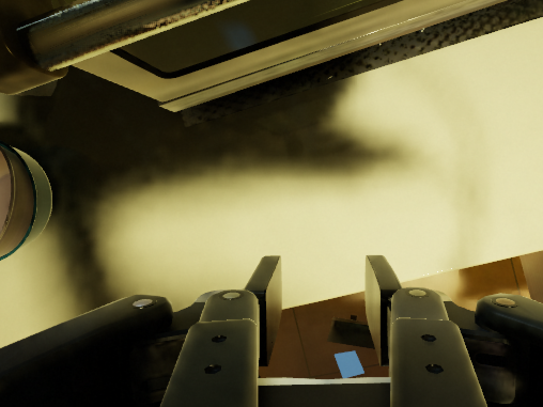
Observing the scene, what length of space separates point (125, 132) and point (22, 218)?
11.3 centimetres

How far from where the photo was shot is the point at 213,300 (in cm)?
9.3

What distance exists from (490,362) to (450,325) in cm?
2.5

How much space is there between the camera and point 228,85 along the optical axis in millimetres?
327

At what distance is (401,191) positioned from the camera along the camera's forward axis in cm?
33.4

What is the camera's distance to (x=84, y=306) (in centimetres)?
42.2

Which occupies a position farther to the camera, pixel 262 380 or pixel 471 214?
pixel 471 214

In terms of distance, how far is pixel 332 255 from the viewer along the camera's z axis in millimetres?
352

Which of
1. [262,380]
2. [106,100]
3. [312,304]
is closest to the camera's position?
[262,380]

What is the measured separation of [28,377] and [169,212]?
12.97 inches

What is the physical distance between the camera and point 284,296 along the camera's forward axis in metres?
0.366

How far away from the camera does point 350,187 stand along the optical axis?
34.6 centimetres

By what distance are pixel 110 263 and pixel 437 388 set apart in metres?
0.406

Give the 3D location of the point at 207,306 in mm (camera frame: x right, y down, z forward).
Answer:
(-14, 23, 91)

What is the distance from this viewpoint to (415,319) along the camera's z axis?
68 millimetres

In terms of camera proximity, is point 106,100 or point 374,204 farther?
point 106,100

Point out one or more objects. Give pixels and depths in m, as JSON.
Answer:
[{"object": "teal bowl", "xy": [33, 173], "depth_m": 0.389}]

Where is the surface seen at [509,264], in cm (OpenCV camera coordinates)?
(73.7, 19.0, 113.3)
